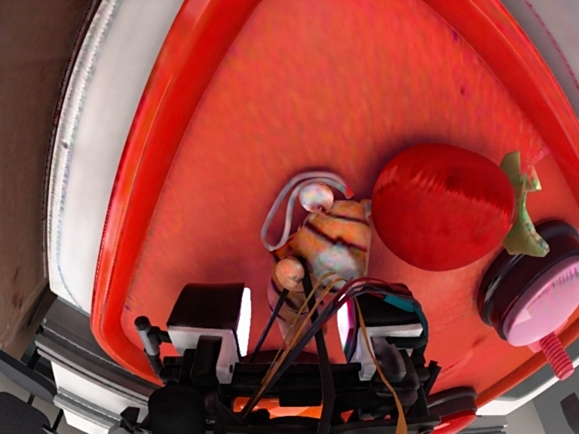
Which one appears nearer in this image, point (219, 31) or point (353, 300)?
point (219, 31)

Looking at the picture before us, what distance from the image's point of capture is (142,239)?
0.134 m

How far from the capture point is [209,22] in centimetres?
7.6

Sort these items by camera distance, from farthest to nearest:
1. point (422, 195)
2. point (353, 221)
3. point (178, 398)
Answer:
point (353, 221), point (422, 195), point (178, 398)

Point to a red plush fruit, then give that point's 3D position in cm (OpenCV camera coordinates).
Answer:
[455, 218], at (4.8, 0.0, 7.7)

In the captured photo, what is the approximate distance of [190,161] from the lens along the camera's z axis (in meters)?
0.114

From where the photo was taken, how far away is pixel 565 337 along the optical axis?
202 mm

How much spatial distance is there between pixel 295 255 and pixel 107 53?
0.113m

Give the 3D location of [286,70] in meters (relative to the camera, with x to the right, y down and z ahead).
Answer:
(-0.001, -0.051, 0.096)

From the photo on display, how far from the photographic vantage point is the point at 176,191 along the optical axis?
0.121 metres

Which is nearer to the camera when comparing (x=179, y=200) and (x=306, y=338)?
(x=306, y=338)

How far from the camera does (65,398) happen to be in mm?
268

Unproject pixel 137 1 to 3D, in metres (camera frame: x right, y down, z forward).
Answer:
(-0.058, -0.082, 0.083)

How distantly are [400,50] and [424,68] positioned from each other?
0.44 inches

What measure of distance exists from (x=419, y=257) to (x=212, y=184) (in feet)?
0.274

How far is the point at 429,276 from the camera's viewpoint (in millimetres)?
149

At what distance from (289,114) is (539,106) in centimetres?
10.7

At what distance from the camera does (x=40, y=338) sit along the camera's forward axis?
162mm
